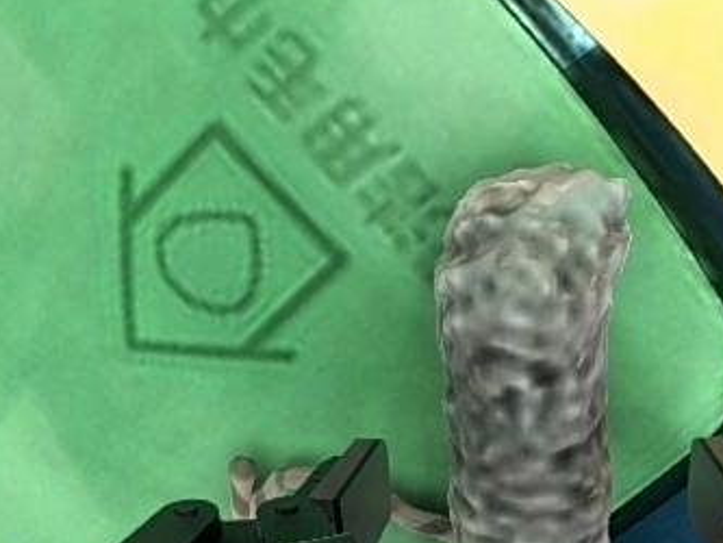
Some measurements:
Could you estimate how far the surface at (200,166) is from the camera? 16.5 centimeters
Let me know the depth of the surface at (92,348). 18.5 centimeters
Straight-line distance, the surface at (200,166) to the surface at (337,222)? 4.1 centimeters
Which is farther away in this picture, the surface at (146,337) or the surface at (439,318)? the surface at (146,337)
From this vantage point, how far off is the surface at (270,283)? 17.0 centimeters
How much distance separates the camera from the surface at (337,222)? 16.3 centimeters
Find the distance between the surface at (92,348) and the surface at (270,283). 6.7 centimeters
